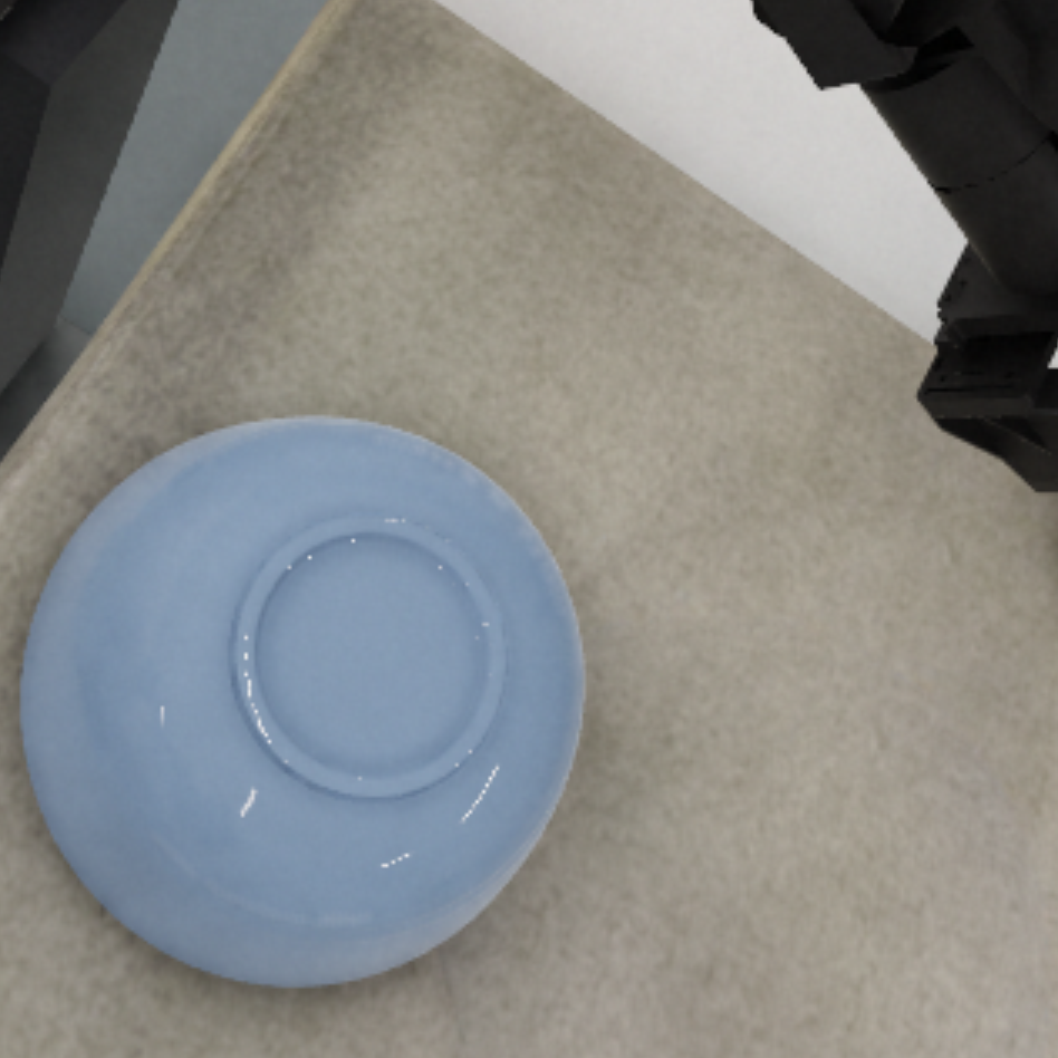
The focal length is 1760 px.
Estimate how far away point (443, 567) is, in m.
0.582
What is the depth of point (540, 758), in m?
0.582
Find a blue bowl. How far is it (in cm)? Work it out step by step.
Location: (303, 607)
Edge pixels: (97, 900), (505, 492)
Size in the image = √((505 − 97)² + (900 − 492)²) = 577 px
Actual size ≈ 18.8 cm
Depth = focal length × actual size ÷ size in the image = 1760 × 18.8 ÷ 577 = 57.3 cm
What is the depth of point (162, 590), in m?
0.555
